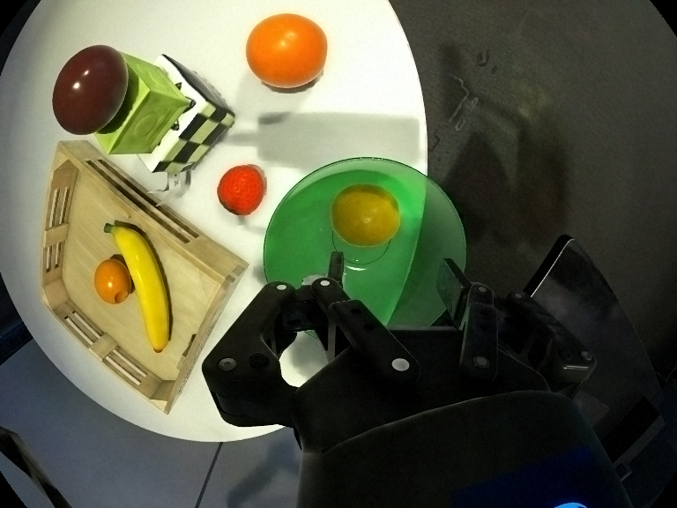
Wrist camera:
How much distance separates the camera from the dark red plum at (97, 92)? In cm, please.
8.7cm

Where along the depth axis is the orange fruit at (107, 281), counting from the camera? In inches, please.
9.9in

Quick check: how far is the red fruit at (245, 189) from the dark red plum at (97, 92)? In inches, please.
5.9in

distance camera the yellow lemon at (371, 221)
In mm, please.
214mm

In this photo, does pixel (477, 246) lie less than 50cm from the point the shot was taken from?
no

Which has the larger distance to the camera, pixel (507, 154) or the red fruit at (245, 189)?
pixel (507, 154)

